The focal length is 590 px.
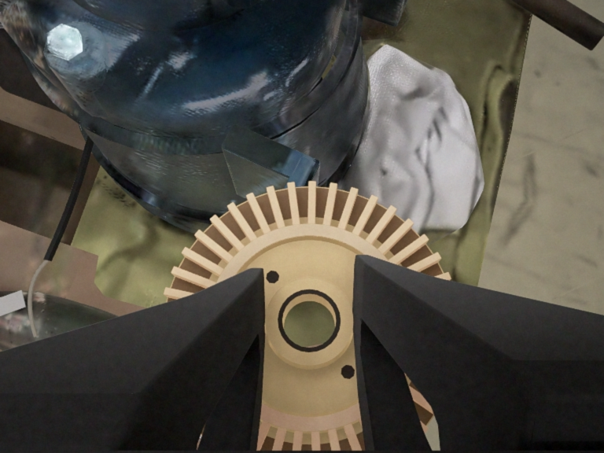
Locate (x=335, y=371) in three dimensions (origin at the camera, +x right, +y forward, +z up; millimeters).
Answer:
(7, 116, -28)

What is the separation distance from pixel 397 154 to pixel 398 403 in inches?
7.94

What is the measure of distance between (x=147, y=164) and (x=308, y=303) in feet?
0.38

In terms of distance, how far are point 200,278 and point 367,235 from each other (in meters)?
0.04

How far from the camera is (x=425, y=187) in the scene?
28.0cm

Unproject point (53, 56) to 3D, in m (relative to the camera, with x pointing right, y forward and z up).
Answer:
(-0.067, 0.160, 0.046)

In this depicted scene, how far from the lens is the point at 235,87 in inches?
6.71

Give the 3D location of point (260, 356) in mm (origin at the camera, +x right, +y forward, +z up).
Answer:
(-7, 104, -23)

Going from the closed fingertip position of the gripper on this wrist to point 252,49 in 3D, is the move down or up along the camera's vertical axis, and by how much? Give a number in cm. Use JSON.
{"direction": "up", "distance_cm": 6.3}

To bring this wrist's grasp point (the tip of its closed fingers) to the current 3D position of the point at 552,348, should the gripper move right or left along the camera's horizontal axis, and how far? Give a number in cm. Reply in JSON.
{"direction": "right", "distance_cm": 1.6}

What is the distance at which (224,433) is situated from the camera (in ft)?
0.30

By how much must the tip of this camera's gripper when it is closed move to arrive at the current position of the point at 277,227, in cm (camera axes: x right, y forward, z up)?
(-0.7, 1.1, 1.3)

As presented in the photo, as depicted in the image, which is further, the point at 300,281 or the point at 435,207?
the point at 435,207

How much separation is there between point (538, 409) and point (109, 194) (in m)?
0.30

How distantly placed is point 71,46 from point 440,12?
0.24 m

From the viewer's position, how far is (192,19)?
0.534 ft

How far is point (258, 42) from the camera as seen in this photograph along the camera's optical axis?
0.554ft

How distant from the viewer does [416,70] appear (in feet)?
0.98

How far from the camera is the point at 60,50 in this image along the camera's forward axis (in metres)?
0.15

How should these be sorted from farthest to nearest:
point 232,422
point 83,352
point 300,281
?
point 300,281 > point 232,422 > point 83,352

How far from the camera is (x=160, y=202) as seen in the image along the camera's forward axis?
26.6 cm

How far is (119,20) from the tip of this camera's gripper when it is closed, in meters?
0.10

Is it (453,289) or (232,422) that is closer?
(453,289)

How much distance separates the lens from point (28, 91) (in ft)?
0.87

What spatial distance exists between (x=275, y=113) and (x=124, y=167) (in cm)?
7.7

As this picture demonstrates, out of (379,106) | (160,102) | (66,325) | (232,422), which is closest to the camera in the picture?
(232,422)

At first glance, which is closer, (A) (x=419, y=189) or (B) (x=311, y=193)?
(B) (x=311, y=193)
